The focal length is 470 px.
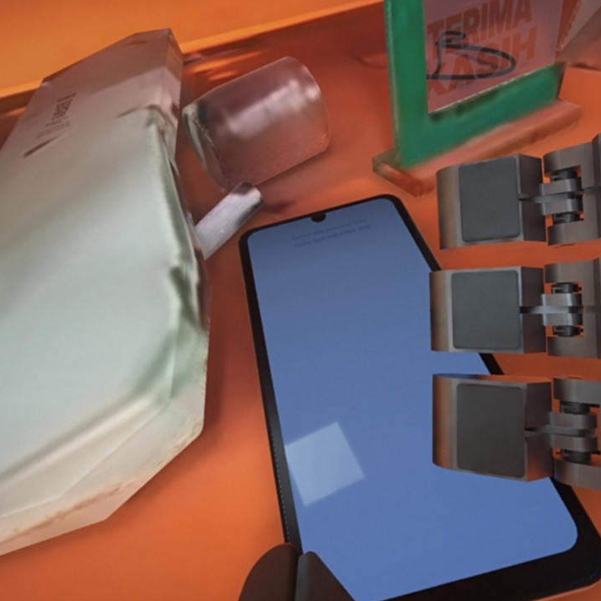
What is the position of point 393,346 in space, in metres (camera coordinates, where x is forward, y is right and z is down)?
(0.169, 0.033, 0.016)

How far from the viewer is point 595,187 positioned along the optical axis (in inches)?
4.91

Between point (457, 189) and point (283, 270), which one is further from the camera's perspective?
point (283, 270)

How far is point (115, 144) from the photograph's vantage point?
25.9cm

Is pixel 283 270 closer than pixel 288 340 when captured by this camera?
No

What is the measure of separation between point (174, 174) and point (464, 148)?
151 mm

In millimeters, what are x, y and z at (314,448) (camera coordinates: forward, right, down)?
(149, 5, 47)

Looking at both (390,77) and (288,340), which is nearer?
(288,340)

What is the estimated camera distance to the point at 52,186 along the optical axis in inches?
9.76

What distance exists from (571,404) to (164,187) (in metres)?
0.179

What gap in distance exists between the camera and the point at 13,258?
0.212 m

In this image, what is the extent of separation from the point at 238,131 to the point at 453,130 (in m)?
0.111

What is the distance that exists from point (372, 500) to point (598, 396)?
2.60 inches

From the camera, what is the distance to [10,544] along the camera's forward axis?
0.459 ft

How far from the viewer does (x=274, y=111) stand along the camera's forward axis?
0.232 meters

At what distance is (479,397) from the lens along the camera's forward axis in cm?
12.0

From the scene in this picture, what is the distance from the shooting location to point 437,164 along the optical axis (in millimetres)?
236
